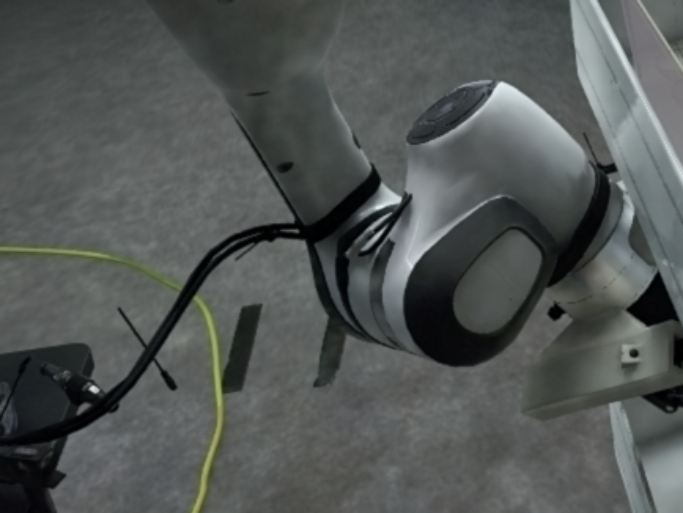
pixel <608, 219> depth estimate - 35.8 in.
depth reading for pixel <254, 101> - 34.5 in.
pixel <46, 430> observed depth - 35.8 in.
